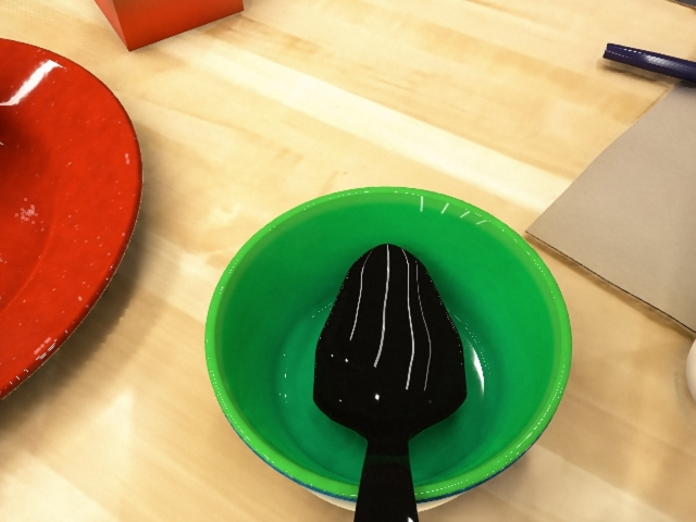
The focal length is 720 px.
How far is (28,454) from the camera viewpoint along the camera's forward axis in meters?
0.270

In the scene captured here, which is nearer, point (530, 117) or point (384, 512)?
point (384, 512)

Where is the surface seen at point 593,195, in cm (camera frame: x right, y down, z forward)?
(11.5, -3.1, 33.7)

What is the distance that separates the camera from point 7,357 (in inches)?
10.57

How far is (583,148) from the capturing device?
359 millimetres

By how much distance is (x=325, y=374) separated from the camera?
0.259 meters

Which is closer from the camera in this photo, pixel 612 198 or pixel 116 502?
pixel 116 502

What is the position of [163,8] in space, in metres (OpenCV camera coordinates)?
(-0.105, -0.143, 0.407)

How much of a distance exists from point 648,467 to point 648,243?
10.4 centimetres

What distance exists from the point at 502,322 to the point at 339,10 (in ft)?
0.827

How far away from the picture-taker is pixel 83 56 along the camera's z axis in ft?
1.364

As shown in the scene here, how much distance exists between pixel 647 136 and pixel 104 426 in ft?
0.941

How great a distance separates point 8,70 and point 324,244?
0.709ft

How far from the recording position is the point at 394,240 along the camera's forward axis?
0.919 ft

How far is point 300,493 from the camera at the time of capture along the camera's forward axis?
25.8 cm

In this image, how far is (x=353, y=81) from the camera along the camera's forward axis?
0.395 metres

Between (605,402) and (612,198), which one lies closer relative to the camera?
(605,402)
